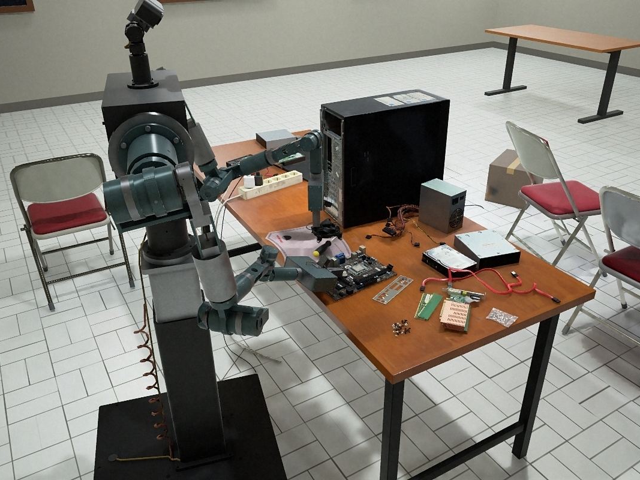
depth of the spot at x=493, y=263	1.8 meters
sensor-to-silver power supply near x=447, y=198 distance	1.9 meters
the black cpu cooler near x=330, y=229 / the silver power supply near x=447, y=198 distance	0.4 meters
